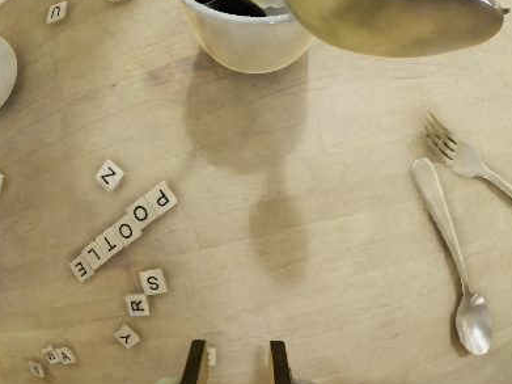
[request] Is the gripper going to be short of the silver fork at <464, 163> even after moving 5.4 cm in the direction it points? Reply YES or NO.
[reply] YES.
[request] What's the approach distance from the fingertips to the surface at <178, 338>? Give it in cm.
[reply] 8.4 cm.
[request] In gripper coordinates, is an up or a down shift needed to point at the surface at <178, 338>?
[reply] Down.
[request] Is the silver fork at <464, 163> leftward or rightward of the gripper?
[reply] Right.
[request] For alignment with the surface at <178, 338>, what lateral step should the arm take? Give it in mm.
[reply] Left 54 mm.
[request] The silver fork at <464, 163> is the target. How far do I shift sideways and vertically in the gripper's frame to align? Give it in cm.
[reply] Right 18.0 cm / up 9.9 cm.
